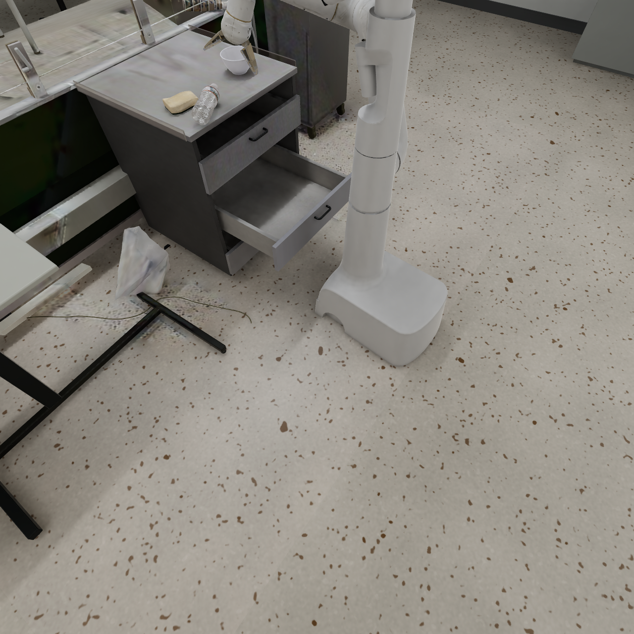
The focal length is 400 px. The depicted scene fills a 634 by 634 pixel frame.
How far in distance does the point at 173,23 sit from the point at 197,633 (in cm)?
257.6

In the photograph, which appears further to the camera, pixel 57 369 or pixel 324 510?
pixel 57 369

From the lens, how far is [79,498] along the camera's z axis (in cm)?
147.8

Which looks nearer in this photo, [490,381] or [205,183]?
[205,183]

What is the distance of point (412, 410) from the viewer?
1.650 metres

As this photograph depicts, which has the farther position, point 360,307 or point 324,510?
point 360,307

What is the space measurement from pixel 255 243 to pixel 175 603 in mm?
1312

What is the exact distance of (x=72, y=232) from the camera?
181.0cm

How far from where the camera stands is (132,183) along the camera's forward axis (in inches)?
76.25

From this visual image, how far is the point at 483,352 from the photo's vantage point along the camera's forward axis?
1796mm

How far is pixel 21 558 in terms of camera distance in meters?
1.372

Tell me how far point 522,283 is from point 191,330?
5.332 ft

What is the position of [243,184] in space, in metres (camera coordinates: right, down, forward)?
(-0.357, -0.643, 1.955)

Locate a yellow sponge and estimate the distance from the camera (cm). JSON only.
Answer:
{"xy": [185, 100], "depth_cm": 144.2}

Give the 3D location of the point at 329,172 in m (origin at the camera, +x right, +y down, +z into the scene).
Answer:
(0.058, -0.663, 1.848)

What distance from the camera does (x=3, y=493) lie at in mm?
1447

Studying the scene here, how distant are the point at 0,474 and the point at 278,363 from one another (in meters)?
1.130

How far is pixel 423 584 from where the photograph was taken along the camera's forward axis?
51.86 inches

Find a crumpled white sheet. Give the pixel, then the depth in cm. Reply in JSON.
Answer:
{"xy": [149, 261], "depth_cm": 185.8}

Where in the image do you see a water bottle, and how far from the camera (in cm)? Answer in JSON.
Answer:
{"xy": [208, 102], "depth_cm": 139.0}
